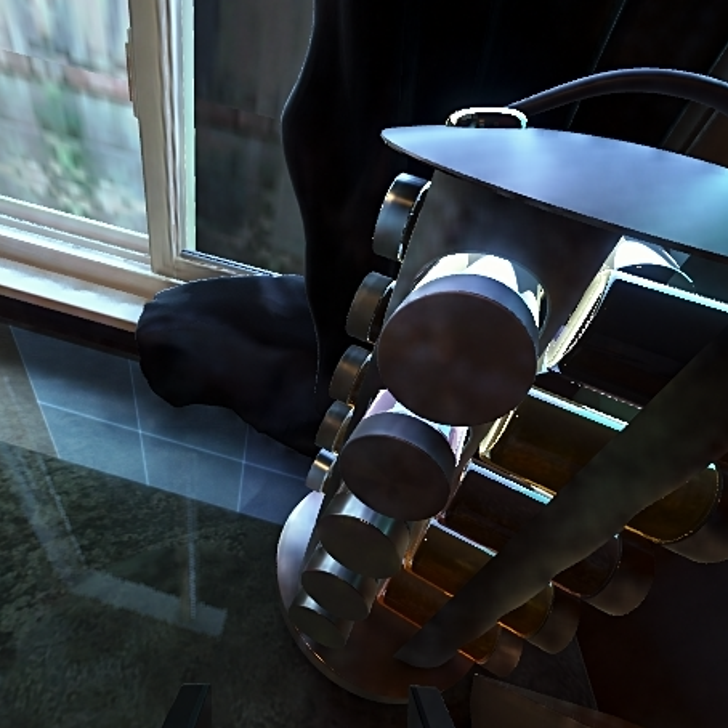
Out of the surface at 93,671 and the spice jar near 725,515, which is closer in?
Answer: the spice jar near 725,515
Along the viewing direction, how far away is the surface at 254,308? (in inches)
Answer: roughly 16.6 in
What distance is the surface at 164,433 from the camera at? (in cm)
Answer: roughly 40.0 cm
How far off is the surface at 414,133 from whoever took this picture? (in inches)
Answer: roughly 5.6 in
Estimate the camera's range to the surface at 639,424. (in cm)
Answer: roughly 13.9 cm
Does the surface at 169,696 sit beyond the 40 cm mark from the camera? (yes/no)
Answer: no
